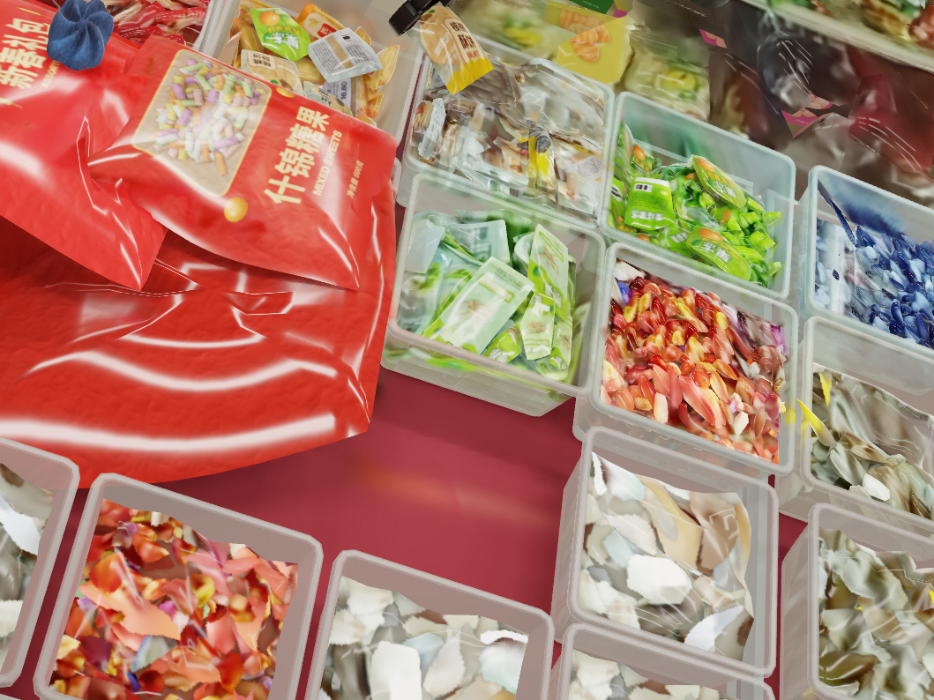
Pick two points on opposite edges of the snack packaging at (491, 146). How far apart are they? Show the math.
Actual span ≈ 10.2 cm
Edges: (464, 137), (528, 160)
Apparent span = sqrt((528 - 464)^2 + (160 - 137)^2) = 68 px
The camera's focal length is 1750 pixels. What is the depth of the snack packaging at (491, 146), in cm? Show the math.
Depth = focal length * actual span / apparent span = 1750 * 10.2 / 68 = 262.5 cm
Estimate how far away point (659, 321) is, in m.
2.458
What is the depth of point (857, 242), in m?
2.793
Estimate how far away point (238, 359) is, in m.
2.177
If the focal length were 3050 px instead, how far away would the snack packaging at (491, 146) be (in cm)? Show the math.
Depth = focal length * actual span / apparent span = 3050 * 10.2 / 68 = 457.5 cm
